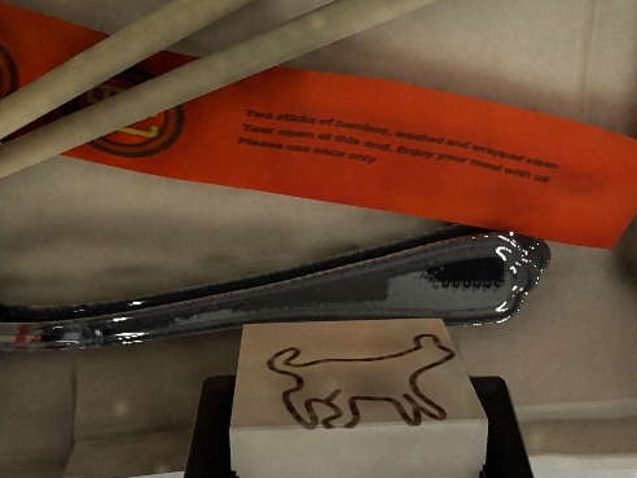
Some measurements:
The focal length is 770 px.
Which is farther out, the spot at pixel (118, 381) or the orange chopstick sleeve at pixel (606, 187)? Format: JSON
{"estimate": "spot at pixel (118, 381)"}
Find the distance between the metal spoon at pixel (484, 276) and the camera. Give it in cm. Format: JSON
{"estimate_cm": 15.1}
Give the depth of the spot at pixel (596, 417) relative to the camera. Give it in cm. Format: JSON
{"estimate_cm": 15.4}
Checking: how far is the spot at pixel (556, 17) from my camera right now in cm? Format: JSON
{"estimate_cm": 12.6}
farther from camera: the spot at pixel (514, 290) than the spot at pixel (232, 464)? Format: JSON
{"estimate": true}
